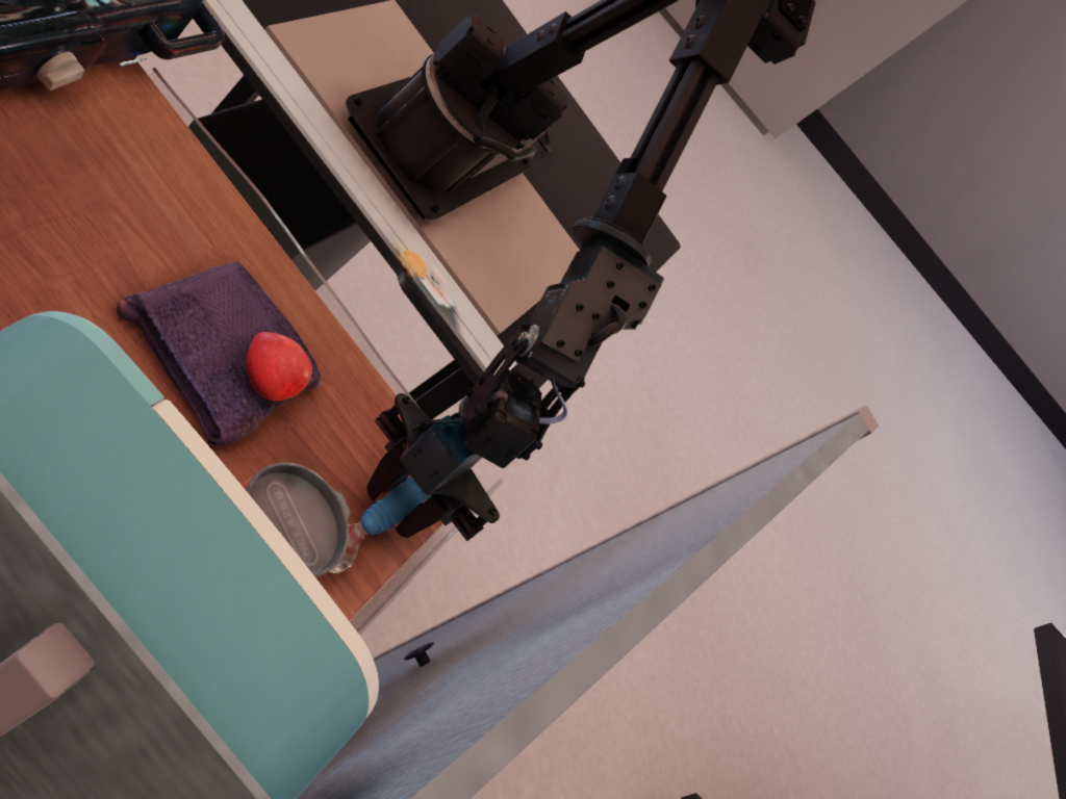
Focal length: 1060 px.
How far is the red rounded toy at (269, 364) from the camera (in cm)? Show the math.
Physical size ≈ 4.1 cm
Edges: (246, 357), (310, 378)
Size in pixels = sqrt((310 - 246)^2 + (378 - 357)^2) = 67 px
Depth = focal length * physical size / size in pixels = 1060 * 4.1 / 67 = 64.9 cm
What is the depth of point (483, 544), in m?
1.852
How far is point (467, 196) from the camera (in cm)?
93.7
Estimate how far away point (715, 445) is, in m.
2.596
